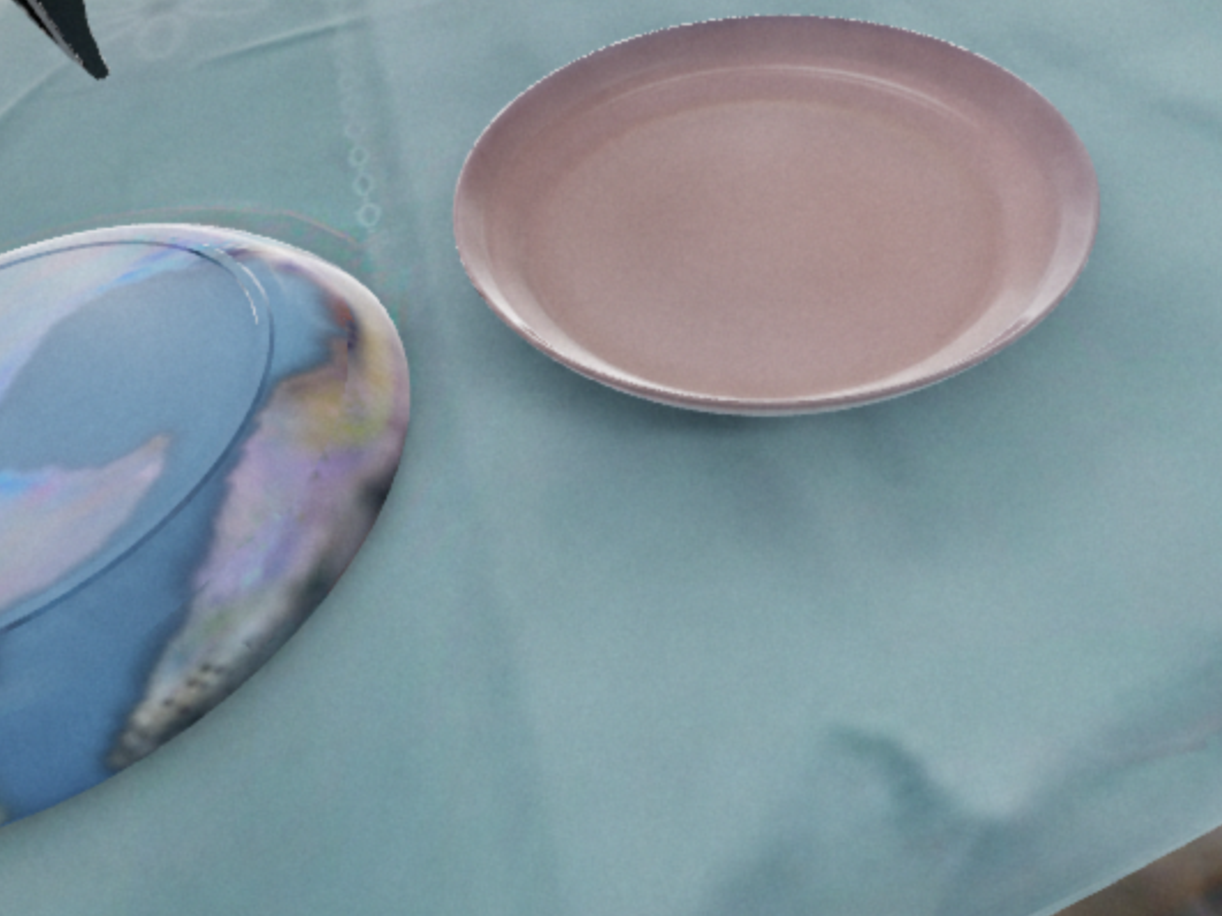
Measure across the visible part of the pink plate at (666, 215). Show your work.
Physical size: about 24.7 cm
Edge pixels: (453, 215), (1100, 215)
Size in the image = 1100 - 453 = 647 px
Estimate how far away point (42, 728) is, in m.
0.192
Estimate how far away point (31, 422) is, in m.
0.239
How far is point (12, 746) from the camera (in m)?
0.190
